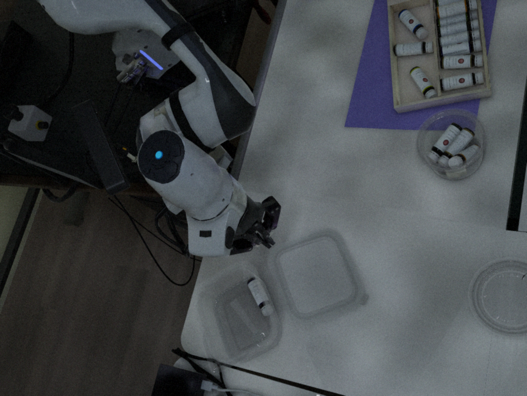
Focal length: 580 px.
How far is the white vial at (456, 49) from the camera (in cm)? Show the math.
Real size ≈ 6.4 cm
Opposite edges: (439, 53), (473, 46)
Size in the image = sqrt((473 - 439)^2 + (53 - 46)^2) = 35 px
Distance = focal length * real size / size in the image = 580 * 6.4 / 35 = 106.1 cm
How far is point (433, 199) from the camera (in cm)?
107.3
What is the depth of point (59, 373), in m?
2.209
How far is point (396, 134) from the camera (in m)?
1.152
